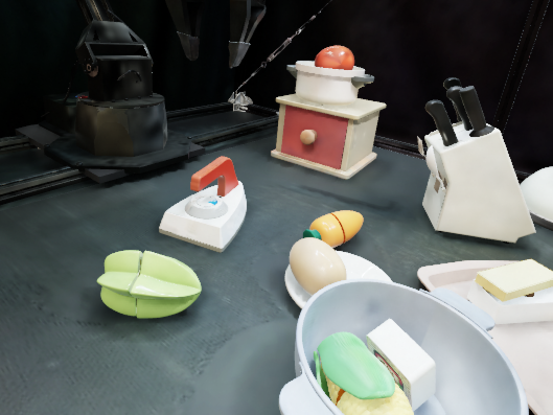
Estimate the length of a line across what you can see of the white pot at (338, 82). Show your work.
Real size: about 5.5 cm
Opposite edges: (326, 104), (330, 69)
Size in the image = sqrt((330 - 326)^2 + (104 - 69)^2) = 35 px
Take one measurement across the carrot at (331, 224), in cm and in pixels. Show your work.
Real size: about 3.5 cm
Opposite edges: (326, 214), (341, 244)
Size in the image = sqrt((341 - 326)^2 + (244 - 214)^2) = 34 px
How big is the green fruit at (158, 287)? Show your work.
Real size: about 7.3 cm
Opposite edges: (103, 273), (196, 298)
Size in the image = sqrt((196 - 103)^2 + (298 - 273)^2) = 96 px
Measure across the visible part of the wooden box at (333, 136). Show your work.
Real size: about 18.0 cm
Opposite edges: (277, 131), (373, 141)
Size in the image = sqrt((373 - 277)^2 + (141 - 131)^2) = 97 px
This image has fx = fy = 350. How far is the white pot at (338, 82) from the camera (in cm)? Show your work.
Depth = focal length * real size / size in the image = 350 * 5.5 / 35 = 55.0 cm
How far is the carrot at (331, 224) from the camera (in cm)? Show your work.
Depth = focal length * real size / size in the image = 350 * 3.5 / 34 = 36.0 cm
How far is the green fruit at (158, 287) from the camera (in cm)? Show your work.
Depth = focal length * real size / size in the image = 350 * 7.3 / 96 = 26.6 cm
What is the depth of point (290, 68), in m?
0.603
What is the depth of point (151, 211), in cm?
42.1
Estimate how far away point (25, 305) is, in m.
0.273
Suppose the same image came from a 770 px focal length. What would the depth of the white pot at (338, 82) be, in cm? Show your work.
Depth = focal length * real size / size in the image = 770 * 5.5 / 35 = 121.0 cm
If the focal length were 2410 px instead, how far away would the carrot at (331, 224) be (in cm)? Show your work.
Depth = focal length * real size / size in the image = 2410 * 3.5 / 34 = 248.1 cm
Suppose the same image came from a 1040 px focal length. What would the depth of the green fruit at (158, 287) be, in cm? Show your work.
Depth = focal length * real size / size in the image = 1040 * 7.3 / 96 = 79.1 cm
